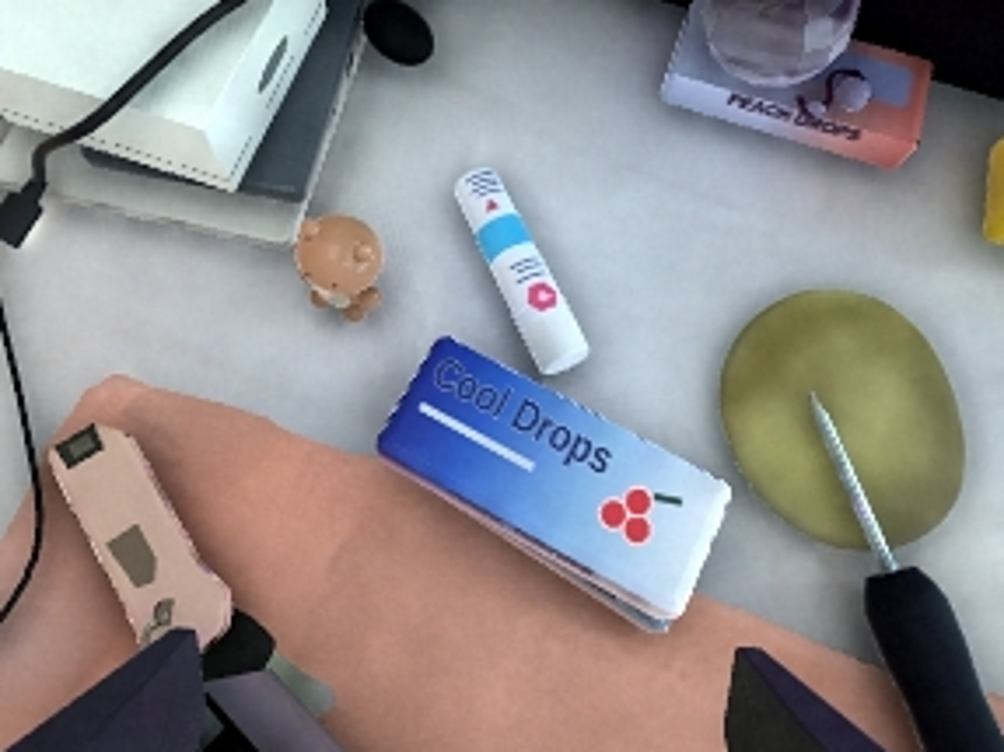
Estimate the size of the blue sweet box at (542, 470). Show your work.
True size ≈ 8.7 cm
Opposite edges: (402, 395), (706, 558)
Size in the image = √((706 − 402)² + (558 − 395)²) = 345 px
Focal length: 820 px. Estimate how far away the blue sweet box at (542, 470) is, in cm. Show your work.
Distance from the camera = focal length × true size / size in the image = 820 × 8.7 / 345 = 20.7 cm
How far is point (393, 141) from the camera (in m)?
0.290
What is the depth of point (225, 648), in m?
0.222
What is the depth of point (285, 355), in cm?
26.0
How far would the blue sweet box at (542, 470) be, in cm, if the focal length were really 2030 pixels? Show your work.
Distance from the camera = focal length × true size / size in the image = 2030 × 8.7 / 345 = 51.2 cm
